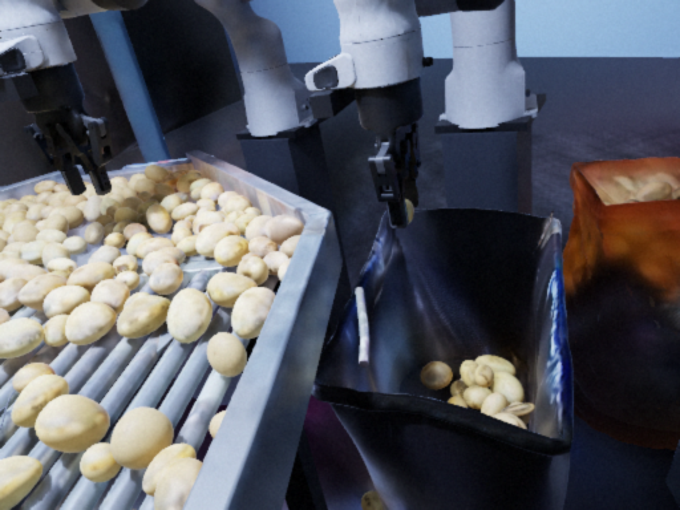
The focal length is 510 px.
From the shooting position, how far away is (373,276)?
724 mm

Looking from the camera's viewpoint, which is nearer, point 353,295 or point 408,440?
point 408,440

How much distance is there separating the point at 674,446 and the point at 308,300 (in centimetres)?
103.2

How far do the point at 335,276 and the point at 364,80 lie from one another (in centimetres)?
21.9

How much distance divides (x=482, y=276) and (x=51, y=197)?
2.623 feet

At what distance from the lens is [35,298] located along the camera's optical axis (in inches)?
23.37

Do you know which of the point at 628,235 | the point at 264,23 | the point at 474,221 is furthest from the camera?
the point at 264,23

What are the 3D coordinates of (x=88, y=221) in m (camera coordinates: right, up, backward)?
(-0.430, 0.058, -0.874)

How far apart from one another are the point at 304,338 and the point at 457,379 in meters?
0.47

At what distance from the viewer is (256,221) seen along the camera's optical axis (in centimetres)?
66.8

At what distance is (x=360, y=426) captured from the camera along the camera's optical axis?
54.5cm

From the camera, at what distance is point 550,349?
0.57 meters

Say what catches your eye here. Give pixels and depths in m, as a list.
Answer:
- yellow potato (223, 255): 0.614 m

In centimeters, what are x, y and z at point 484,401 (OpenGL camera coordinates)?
(21.0, -21.4, -74.6)

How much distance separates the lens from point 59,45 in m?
0.62

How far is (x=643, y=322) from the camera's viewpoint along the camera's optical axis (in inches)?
38.10

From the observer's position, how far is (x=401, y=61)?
0.53m

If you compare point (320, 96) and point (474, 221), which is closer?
point (320, 96)
